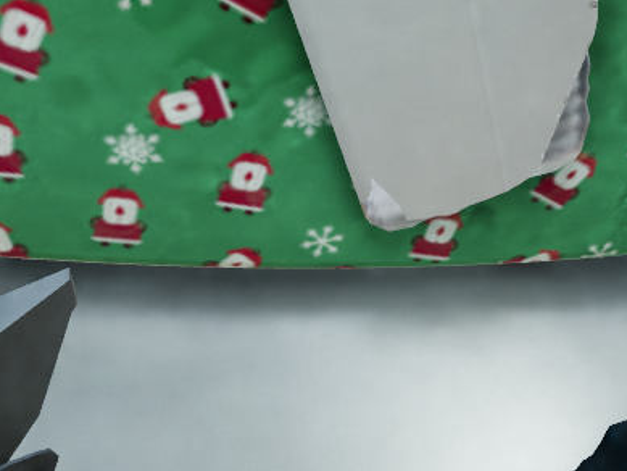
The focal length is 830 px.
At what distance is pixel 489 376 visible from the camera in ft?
0.93

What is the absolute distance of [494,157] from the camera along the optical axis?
22.0 cm

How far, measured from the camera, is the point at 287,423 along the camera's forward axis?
0.872 ft

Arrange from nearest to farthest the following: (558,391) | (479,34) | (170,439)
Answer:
(479,34) < (170,439) < (558,391)

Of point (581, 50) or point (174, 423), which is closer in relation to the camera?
point (581, 50)

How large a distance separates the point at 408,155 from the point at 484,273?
0.318 feet

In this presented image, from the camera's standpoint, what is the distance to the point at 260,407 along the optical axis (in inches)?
10.51

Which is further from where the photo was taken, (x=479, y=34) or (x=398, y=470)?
(x=398, y=470)

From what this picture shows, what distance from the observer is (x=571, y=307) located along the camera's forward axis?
11.83 inches

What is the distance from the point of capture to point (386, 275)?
29.7 centimetres

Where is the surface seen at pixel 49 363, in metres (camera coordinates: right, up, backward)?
(-0.030, -0.015, -0.097)

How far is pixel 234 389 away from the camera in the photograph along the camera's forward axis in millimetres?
268

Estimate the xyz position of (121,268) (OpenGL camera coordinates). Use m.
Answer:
(-0.064, -0.011, -0.280)

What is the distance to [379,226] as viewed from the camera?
0.790ft

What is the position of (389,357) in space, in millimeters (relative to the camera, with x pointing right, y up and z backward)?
(26, -41, -282)

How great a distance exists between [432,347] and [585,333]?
0.191ft

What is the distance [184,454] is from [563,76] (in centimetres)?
15.6

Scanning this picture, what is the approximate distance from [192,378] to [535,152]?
0.420 ft

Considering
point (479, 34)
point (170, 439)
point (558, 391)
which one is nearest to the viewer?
point (479, 34)

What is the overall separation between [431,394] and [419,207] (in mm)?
76

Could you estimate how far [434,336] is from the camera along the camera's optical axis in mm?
288

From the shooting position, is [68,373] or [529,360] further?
[529,360]

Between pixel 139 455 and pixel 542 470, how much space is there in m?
0.13
